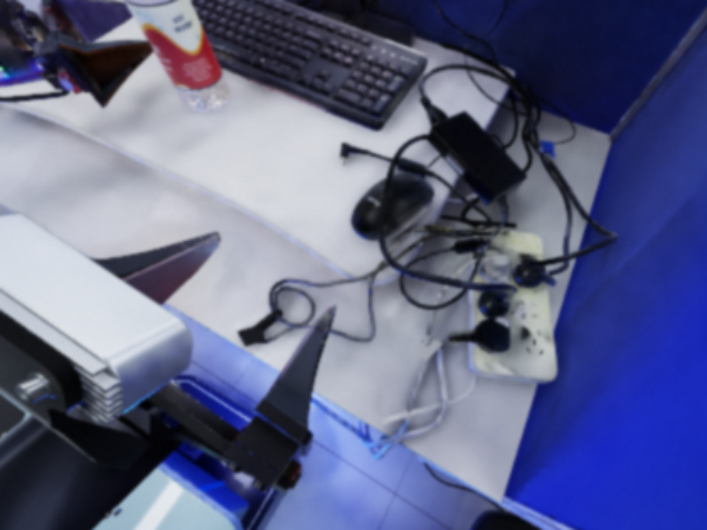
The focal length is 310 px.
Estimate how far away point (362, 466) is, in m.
0.933
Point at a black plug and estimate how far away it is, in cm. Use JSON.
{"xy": [541, 276], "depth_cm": 36.2}
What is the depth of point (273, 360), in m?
0.349
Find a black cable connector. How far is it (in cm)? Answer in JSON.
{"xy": [251, 339], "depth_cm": 34.9}
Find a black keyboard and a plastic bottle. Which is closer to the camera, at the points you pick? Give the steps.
Black keyboard: at (361, 84), depth ≈ 44.1 cm
Plastic bottle: at (177, 34), depth ≈ 35.2 cm
Comparison: 35.2 < 44.1
Answer: plastic bottle
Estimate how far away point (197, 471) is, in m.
0.751
